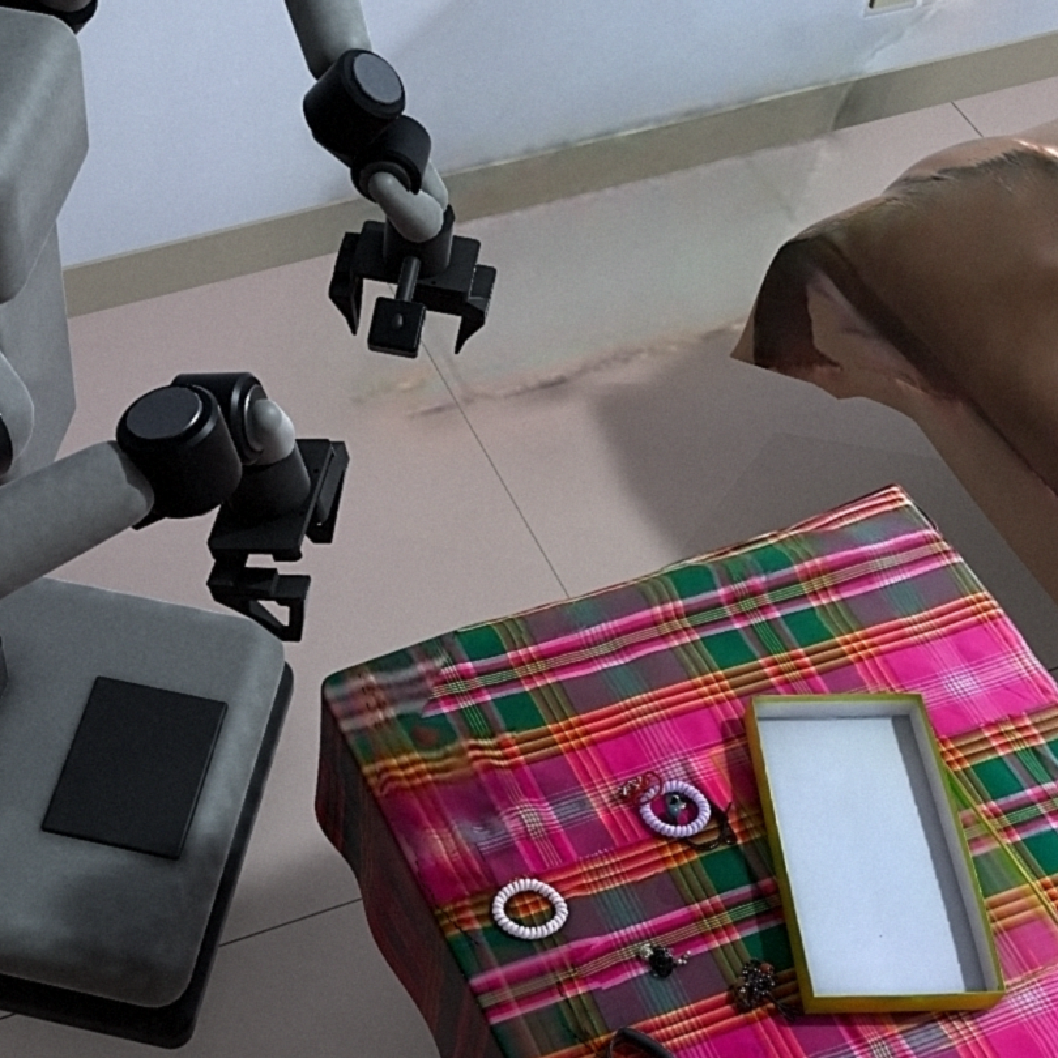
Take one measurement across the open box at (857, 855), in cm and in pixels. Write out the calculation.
Actual size: about 16.5 cm
Edges: (776, 872), (964, 833)
Size in the image = sqrt((964 - 776)^2 + (872 - 833)^2) = 192 px
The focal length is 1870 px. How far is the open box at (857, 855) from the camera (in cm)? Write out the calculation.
Depth = focal length * actual size / size in the image = 1870 * 16.5 / 192 = 160.7 cm
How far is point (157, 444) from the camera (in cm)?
109.4
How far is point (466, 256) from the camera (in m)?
1.588
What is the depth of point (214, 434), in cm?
109.9
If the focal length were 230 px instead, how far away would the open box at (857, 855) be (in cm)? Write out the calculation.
Depth = focal length * actual size / size in the image = 230 * 16.5 / 192 = 19.8 cm
